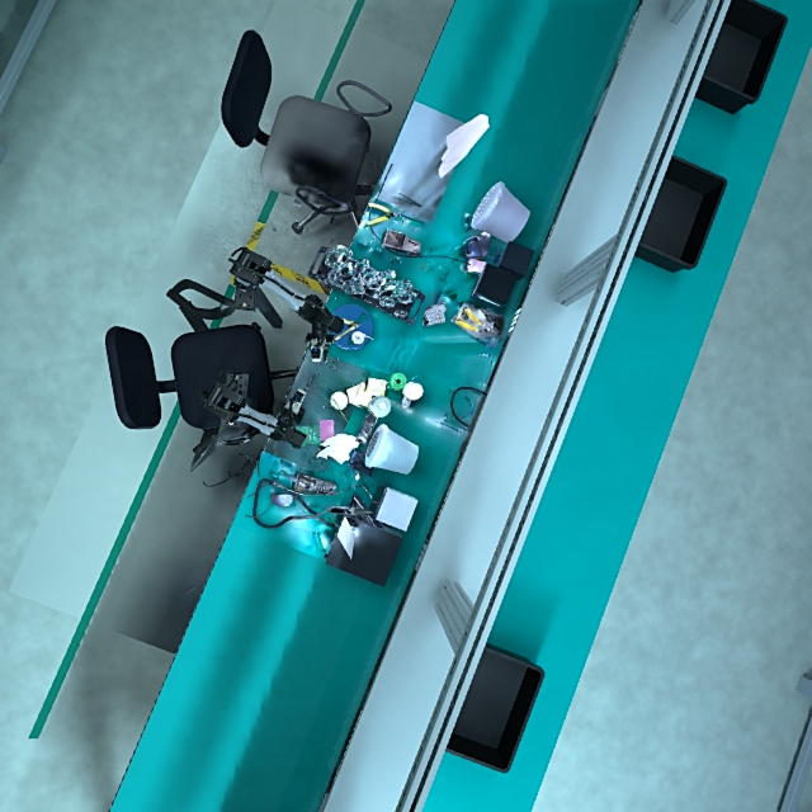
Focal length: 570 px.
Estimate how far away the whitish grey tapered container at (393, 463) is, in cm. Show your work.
Physical size ≈ 18.2 cm
Edges: (368, 446), (408, 473)
Apparent size = √((408 - 368)² + (473 - 446)²) = 48 px
Depth = focal length · physical size / apparent size = 570 · 18.2 / 48 = 216.1 cm
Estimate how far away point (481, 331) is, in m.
2.29
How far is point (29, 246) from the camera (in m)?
2.96
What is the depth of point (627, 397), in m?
2.33
